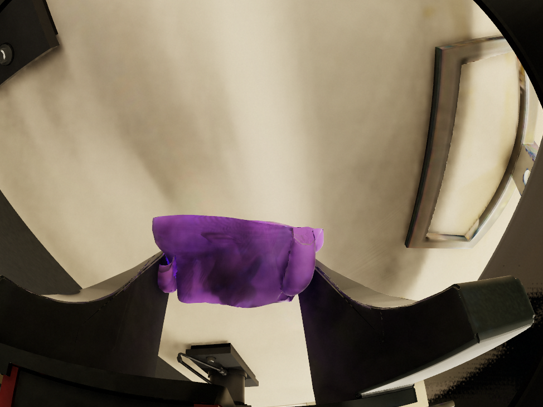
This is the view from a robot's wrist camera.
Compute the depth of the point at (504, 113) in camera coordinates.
18.7 cm

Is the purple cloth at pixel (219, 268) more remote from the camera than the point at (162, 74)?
nope

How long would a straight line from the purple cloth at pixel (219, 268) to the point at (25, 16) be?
19.1 cm

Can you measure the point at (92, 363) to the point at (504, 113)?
31.3 cm

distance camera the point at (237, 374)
42.1 cm

